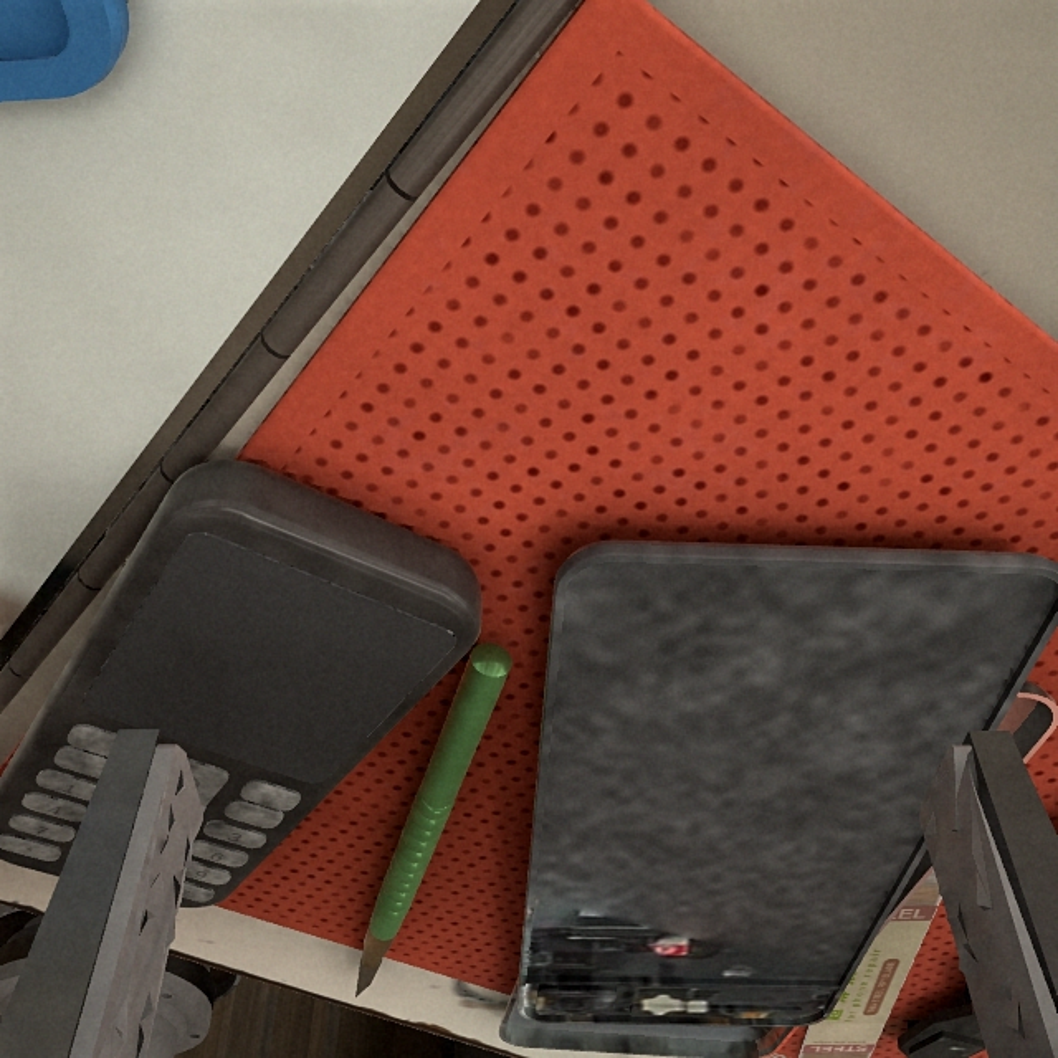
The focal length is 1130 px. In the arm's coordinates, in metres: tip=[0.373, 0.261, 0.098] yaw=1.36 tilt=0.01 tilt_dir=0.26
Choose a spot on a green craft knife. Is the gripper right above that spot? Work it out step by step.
Green craft knife: pixel (473, 703)
Where the gripper would land: (554, 495)
Gap right in the image ≈ -0.012 m
Gap up in the image ≈ -0.039 m
Image right, in the arm's axes = (cos(yaw), sin(yaw)) = (cos(1.36), sin(1.36)) = (0.209, 0.978)
Image up, in the arm's axes = (-sin(yaw), cos(yaw)) = (-0.978, 0.209)
Move = gap right · image right + gap up · image up = -0.012 · (0.209, 0.978) + (-0.039) · (-0.978, 0.209) = (0.036, -0.020) m
Goal = tip + move = (0.373, 0.261) + (0.036, -0.020) = (0.409, 0.241) m
Distance to move = √(0.036² + (-0.020)²) = 0.041 m
Lined up (within 0.02 m)? 0.041 ≥ 0.02, so no
